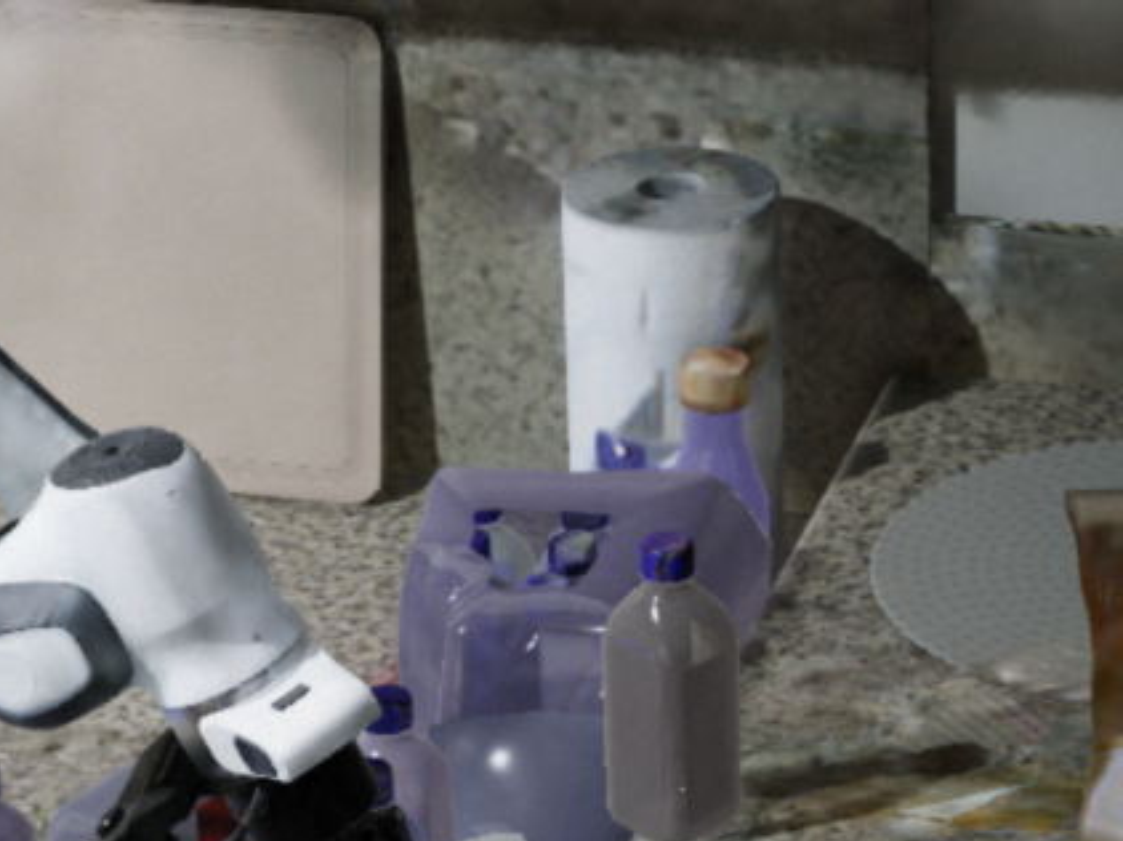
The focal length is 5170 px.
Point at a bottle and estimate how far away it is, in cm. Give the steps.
Pixel: (669, 658)
Endpoints: (604, 709), (739, 707)
Span in pixels = sqrt((739 - 604)^2 + (709 - 707)^2) = 135 px
Physical span ≈ 7.6 cm
Distance = focal length * physical span / span in pixels = 5170 * 7.6 / 135 = 291.1 cm
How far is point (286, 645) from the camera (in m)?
2.65
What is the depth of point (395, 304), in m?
3.62
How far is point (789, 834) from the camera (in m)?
2.96
